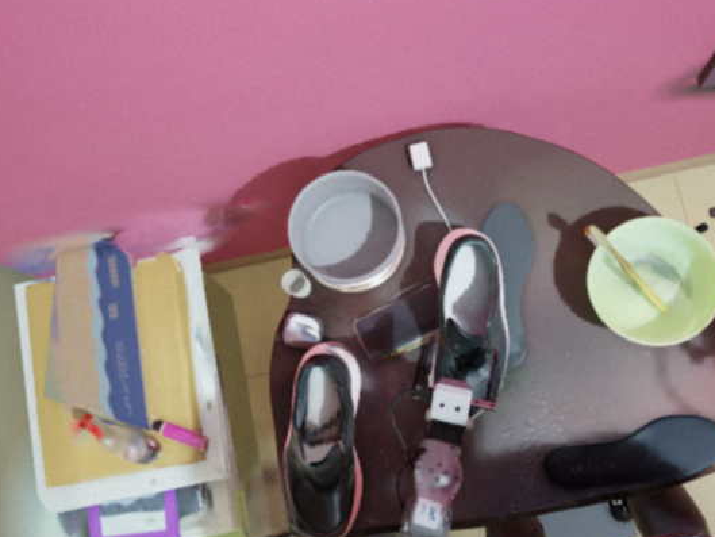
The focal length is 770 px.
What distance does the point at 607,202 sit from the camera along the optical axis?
4.003 feet

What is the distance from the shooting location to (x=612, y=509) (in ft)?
5.789

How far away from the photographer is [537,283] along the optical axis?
1209 mm

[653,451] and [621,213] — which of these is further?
[621,213]

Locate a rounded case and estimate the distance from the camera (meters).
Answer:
(310,333), 1.220 meters

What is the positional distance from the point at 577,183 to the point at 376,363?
42.9 centimetres

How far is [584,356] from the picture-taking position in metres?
1.178

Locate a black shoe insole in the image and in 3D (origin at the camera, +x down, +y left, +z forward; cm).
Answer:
(695, 445), at (25.9, -49.4, 112.5)

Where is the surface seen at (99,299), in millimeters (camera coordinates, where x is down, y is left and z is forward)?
(64, 534, 1598)

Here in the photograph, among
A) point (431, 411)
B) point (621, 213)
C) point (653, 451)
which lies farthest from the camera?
point (621, 213)

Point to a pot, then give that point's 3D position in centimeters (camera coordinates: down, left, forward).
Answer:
[326,221], at (-7.8, 5.1, 127.2)

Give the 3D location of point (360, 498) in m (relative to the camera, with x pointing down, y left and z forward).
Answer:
(0.348, -0.004, 1.164)

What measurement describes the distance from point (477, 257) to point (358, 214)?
21.5cm

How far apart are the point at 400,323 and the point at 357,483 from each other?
253 mm

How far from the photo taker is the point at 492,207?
1243 millimetres

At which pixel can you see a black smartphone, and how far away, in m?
(414, 325), 1.211 m

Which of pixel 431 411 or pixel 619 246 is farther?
pixel 619 246

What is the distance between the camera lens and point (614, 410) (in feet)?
3.793

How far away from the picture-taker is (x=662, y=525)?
1.169 meters

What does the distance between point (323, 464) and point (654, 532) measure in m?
0.527

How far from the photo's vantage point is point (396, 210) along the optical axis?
1.165 meters
